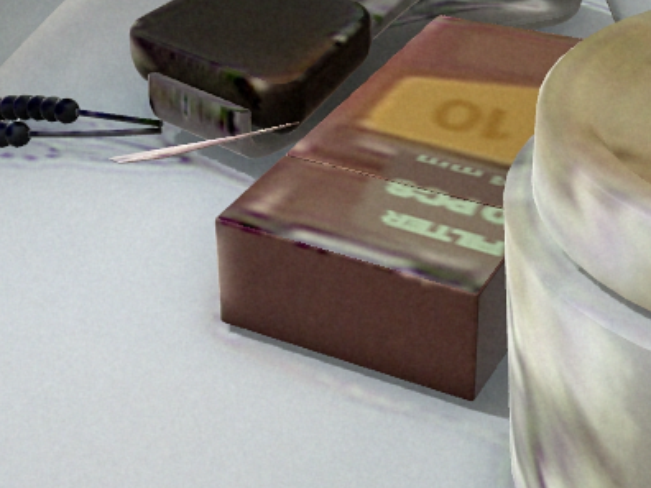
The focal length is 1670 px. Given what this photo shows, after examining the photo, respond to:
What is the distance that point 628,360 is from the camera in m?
0.163

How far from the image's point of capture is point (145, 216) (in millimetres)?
265

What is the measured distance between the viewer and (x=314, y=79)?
0.896 feet

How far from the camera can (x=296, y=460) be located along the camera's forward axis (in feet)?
0.697

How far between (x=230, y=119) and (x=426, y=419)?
74 mm

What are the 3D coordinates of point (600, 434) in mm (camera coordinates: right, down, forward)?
(28, 20, 172)

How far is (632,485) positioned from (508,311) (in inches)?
1.05

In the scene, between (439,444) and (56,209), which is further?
(56,209)

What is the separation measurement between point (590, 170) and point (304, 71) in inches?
4.41

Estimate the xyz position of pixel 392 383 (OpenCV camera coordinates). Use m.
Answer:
(0.009, 0.019, 0.226)

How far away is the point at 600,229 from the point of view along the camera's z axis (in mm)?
165

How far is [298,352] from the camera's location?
23.3cm

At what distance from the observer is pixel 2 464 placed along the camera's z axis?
8.38 inches

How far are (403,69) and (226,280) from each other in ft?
0.180

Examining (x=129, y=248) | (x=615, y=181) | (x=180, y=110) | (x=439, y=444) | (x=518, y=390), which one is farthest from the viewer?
(x=180, y=110)

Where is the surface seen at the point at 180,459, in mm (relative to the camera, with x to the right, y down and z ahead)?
(-19, 27, 213)

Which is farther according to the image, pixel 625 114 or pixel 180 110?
pixel 180 110

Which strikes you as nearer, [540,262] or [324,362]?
[540,262]

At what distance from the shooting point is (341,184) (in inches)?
9.31

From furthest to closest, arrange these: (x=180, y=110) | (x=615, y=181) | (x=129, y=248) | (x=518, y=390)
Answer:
(x=180, y=110)
(x=129, y=248)
(x=518, y=390)
(x=615, y=181)

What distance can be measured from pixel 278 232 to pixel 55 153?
0.071 metres

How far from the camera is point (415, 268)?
217mm
